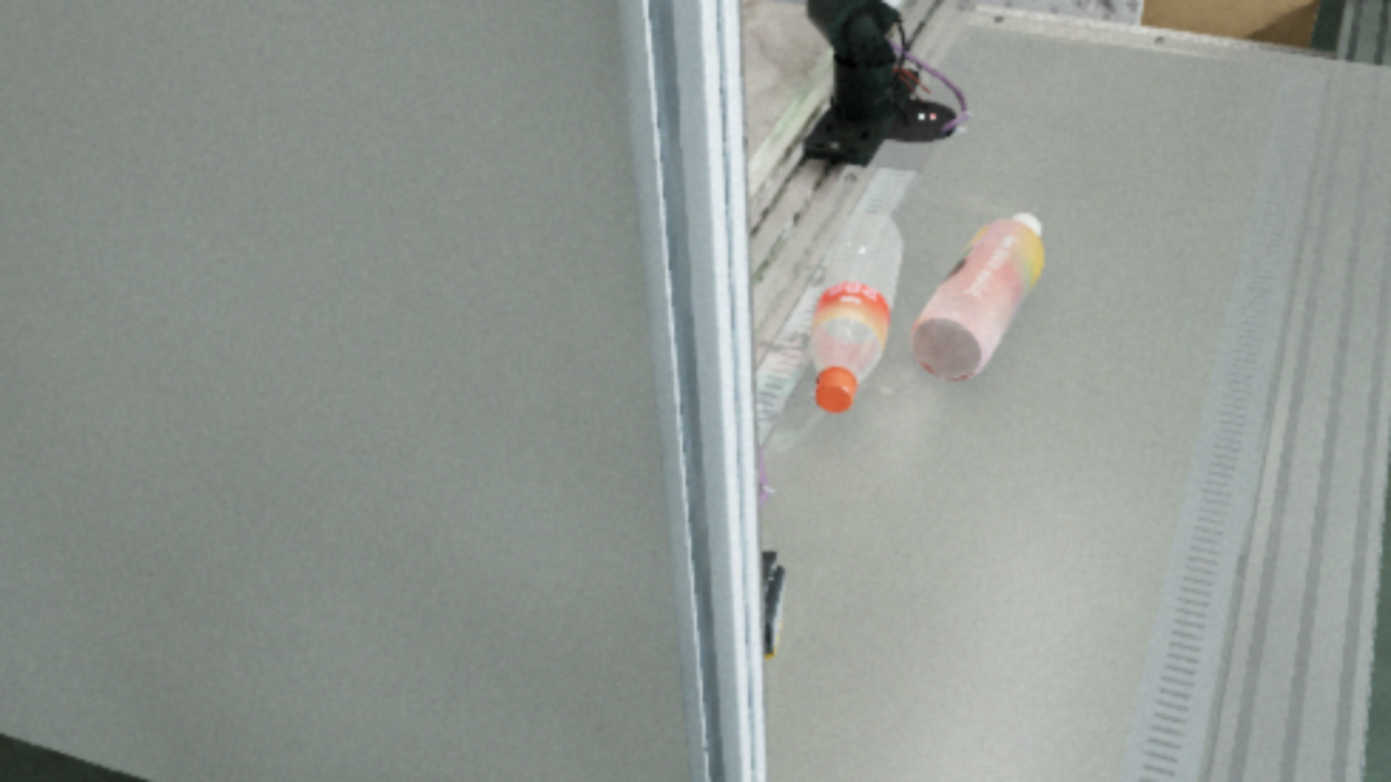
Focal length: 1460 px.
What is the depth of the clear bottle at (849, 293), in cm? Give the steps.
Real size ~ 6.0 cm
Opposite edges: (822, 286), (892, 304)
Apparent size = sqrt((892 - 822)**2 + (304 - 286)**2) = 72 px
Distance from the camera = focal length * real size / apparent size = 1460 * 6.0 / 72 = 121.7 cm
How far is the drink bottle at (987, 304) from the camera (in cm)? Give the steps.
Real size ~ 6.4 cm
Opposite edges: (947, 278), (1012, 321)
Apparent size = sqrt((1012 - 947)**2 + (321 - 278)**2) = 78 px
Distance from the camera = focal length * real size / apparent size = 1460 * 6.4 / 78 = 119.8 cm
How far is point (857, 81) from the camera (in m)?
1.48
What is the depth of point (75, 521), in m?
0.83
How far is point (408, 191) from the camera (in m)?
0.58
